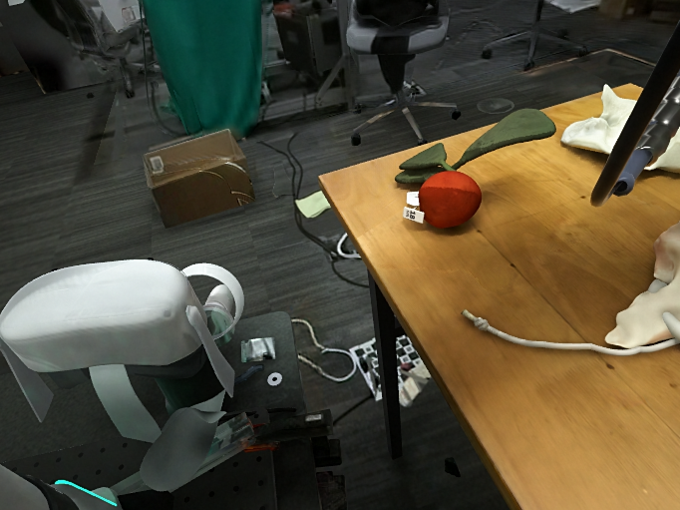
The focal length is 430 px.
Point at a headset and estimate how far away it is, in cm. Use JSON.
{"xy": [152, 324], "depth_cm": 36.9}
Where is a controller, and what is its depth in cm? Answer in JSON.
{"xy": [217, 307], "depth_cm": 52.6}
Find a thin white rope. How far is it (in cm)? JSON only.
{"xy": [478, 321], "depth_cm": 43.3}
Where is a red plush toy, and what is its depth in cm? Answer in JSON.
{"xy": [442, 186], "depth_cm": 51.0}
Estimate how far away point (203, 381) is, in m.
0.48
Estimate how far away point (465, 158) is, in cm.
51.6
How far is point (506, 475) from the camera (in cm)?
33.7
